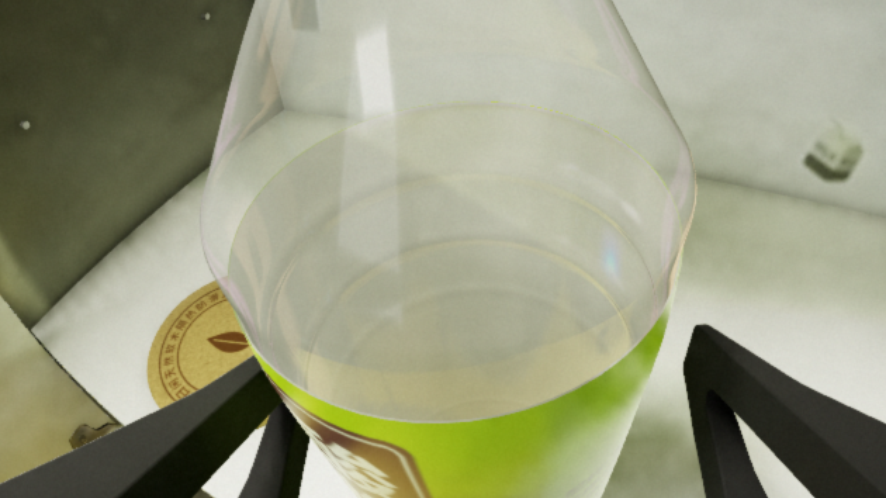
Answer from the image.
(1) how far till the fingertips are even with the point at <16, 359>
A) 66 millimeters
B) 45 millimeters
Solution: B
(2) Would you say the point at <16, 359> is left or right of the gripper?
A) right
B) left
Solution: B
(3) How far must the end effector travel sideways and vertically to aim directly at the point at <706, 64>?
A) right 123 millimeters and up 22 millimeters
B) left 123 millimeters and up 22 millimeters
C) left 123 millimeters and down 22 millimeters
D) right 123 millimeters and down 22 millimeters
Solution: A
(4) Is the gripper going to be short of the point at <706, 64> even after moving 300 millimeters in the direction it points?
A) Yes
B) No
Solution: B
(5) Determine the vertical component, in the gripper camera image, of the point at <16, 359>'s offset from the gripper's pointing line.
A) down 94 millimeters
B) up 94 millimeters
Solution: A
